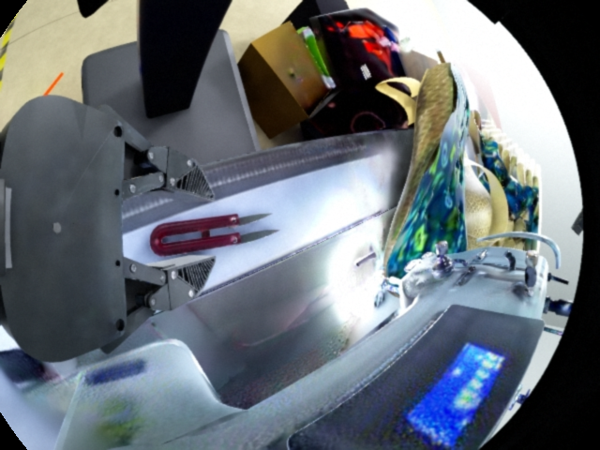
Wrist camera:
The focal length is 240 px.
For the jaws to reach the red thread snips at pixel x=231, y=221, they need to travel 1.3 cm right, 1.2 cm up and 3.2 cm forward.
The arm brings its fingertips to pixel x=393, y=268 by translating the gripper 20.9 cm right, 5.4 cm down and 16.3 cm forward.
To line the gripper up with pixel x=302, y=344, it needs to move 7.7 cm right.
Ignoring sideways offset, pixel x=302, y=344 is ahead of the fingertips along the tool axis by 10.2 cm.
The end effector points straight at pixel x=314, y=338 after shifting 9.2 cm right and 14.0 cm down.
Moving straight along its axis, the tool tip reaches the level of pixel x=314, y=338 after 11.2 cm.
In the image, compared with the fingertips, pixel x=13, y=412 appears lower.
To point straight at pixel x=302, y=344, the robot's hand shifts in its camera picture down.
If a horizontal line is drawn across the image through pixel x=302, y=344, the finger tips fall above it.
